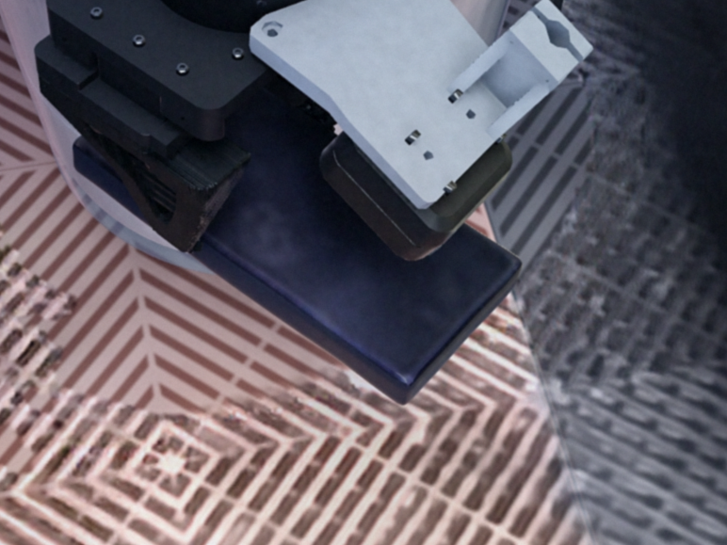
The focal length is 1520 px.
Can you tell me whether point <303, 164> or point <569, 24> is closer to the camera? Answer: point <569, 24>
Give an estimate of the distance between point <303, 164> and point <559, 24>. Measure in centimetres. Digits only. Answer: 13.0
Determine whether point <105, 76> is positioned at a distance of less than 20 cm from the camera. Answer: no
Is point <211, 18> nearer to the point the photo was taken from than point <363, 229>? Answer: yes
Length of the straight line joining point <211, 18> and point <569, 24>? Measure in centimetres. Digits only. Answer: 9.9
